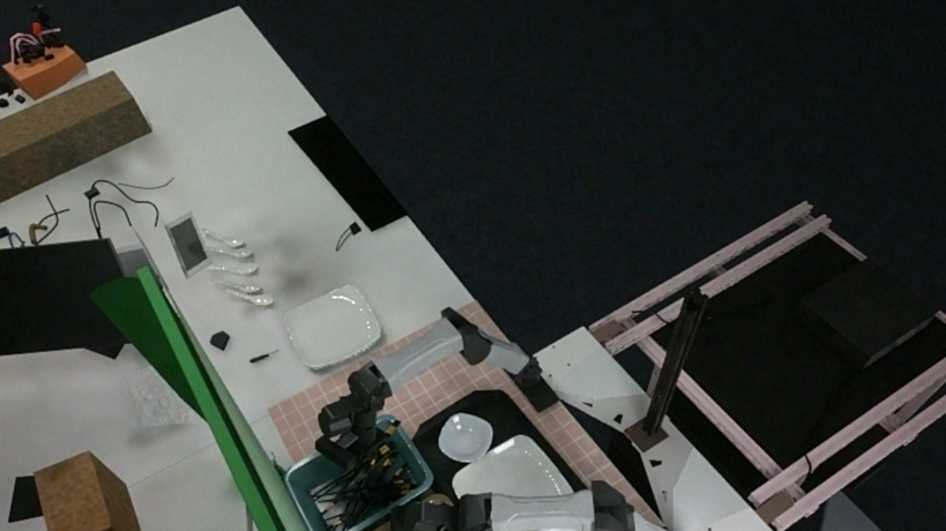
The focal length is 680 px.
Edge to edge, how wide is the dish near (474,445)? Report lengths in m. Just the number.
=> 0.13
Depth-wise, the dish near (474,445) or the flat black rectangle near (333,151): which comes first?
=> dish
Could you tell me whether the plate near (342,330) would fit into a gap 0.1 m wide? Reply YES or NO.
=> NO
